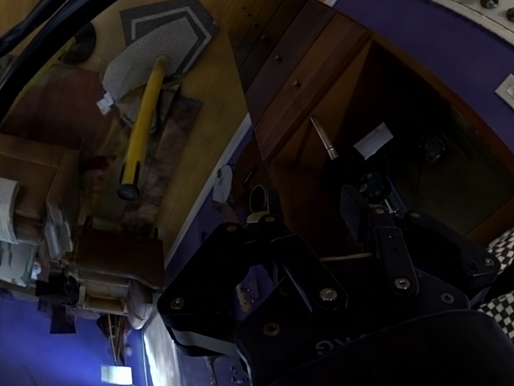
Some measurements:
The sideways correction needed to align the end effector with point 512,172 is 22.1cm right.
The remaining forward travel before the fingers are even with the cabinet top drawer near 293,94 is 41.5cm.
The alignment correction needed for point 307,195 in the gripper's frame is 7.3cm right and 17.1cm down.
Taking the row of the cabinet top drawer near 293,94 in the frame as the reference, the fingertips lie below it.
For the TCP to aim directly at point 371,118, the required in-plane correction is 21.4cm right and 0.2cm up.
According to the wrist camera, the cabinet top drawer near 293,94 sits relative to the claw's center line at 4.4cm up.
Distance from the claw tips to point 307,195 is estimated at 41.5cm.
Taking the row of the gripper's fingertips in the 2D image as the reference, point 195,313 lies below it.
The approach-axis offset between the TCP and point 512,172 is 1.4cm.
